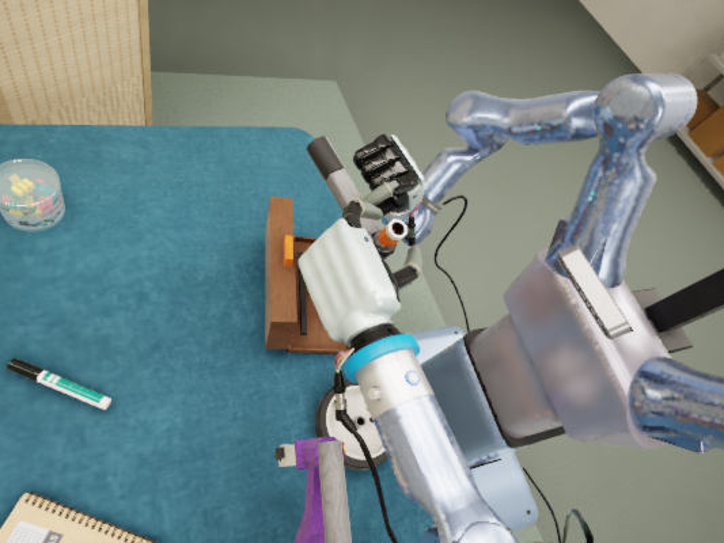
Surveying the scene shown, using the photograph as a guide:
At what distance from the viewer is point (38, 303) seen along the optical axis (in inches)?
26.42

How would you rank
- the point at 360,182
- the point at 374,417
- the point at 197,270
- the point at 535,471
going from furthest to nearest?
the point at 360,182
the point at 535,471
the point at 197,270
the point at 374,417

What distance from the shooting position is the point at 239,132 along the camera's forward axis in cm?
99.6

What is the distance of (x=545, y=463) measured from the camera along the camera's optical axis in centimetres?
176.9

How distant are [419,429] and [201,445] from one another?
17.04 inches

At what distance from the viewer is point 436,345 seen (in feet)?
5.049

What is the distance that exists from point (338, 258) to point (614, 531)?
1.884m

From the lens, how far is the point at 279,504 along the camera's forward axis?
65.3 cm

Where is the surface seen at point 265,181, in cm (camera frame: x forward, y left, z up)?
(95.1, 20.6, 19.2)

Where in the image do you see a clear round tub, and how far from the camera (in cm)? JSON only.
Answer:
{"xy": [37, 190], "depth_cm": 68.3}

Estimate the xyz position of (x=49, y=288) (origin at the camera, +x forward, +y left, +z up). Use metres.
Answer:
(0.688, 0.494, -0.027)

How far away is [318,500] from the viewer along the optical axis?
45.1 centimetres

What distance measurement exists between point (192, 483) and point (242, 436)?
0.093 meters

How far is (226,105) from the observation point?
214.5 cm

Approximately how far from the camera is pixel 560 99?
25.74 inches

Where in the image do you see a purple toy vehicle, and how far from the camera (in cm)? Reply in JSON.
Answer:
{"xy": [326, 490], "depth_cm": 41.5}

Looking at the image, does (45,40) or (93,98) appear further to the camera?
(93,98)

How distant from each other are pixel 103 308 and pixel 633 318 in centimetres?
79.4

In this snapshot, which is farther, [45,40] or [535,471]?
[535,471]
